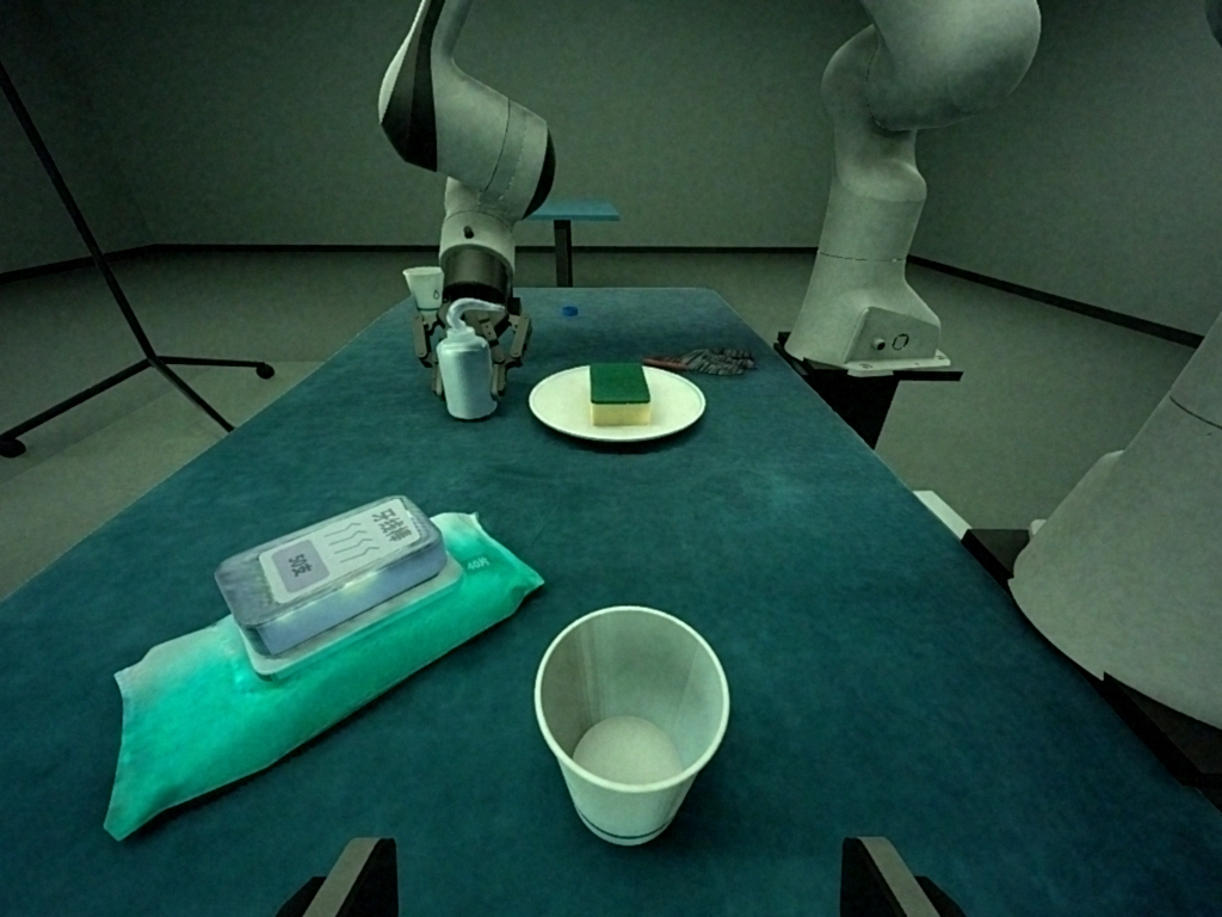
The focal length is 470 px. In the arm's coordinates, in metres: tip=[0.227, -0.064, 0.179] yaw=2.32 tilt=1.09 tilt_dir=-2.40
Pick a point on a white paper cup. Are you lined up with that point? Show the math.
White paper cup: at (615, 724)
Spot straight below the gripper: below the picture
Gap right in the picture: about 0.002 m
Gap up in the picture: about 0.091 m
Picture right, in the arm's axes = (cos(yaw), sin(yaw)) = (cos(2.32), sin(2.32)) = (-0.681, 0.732)
Picture up, in the arm's axes = (-sin(yaw), cos(yaw)) = (-0.732, -0.681)
Move = gap right * picture right + gap up * picture up = 0.002 * (-0.681, 0.732) + 0.091 * (-0.732, -0.681) = (-0.068, -0.061) m
Target = tip + move = (0.227, -0.064) + (-0.068, -0.061) = (0.159, -0.125) m
Length of the move = sqrt((-0.068)^2 + (-0.061)^2) = 0.091 m
Lined up (within 0.02 m)? 0.091 >= 0.02, so no
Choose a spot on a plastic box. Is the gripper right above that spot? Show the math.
Plastic box: at (294, 635)
Spot straight below the gripper: below the picture
Gap right in the picture: about -0.152 m
Gap up in the picture: about 0.104 m
Picture right, in the arm's axes = (cos(yaw), sin(yaw)) = (cos(2.32), sin(2.32)) = (-0.681, 0.732)
Picture up, in the arm's axes = (-sin(yaw), cos(yaw)) = (-0.732, -0.681)
Move = gap right * picture right + gap up * picture up = -0.152 * (-0.681, 0.732) + 0.104 * (-0.732, -0.681) = (0.027, -0.182) m
Target = tip + move = (0.227, -0.064) + (0.027, -0.182) = (0.254, -0.246) m
Length of the move = sqrt(0.027^2 + (-0.182)^2) = 0.184 m
Lined up (within 0.02 m)? 0.184 >= 0.02, so no
